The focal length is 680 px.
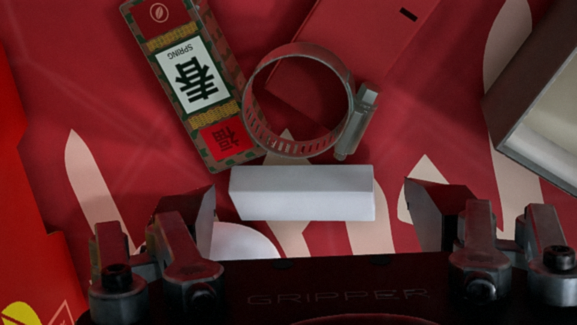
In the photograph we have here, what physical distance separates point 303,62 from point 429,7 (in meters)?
0.043

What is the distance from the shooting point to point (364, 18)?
0.694ft

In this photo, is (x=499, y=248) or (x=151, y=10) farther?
(x=151, y=10)

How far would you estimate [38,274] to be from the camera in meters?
0.265

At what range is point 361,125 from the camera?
217 millimetres

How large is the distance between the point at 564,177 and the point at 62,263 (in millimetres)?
196

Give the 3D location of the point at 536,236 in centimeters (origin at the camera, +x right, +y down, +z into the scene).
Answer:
(4.9, 1.4, 13.4)

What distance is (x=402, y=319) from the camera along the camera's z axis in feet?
0.302

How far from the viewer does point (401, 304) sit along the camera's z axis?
4.79 inches

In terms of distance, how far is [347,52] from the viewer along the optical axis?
0.712 ft

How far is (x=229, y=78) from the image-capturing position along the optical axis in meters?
0.229

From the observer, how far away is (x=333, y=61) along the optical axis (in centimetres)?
21.1

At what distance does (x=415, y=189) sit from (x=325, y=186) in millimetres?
36

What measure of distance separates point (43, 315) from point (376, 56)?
162 millimetres

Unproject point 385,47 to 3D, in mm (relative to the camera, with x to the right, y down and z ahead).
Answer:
(30, -36, 214)

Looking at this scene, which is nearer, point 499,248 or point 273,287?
point 273,287

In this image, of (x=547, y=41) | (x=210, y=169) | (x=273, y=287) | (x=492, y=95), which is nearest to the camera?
(x=273, y=287)

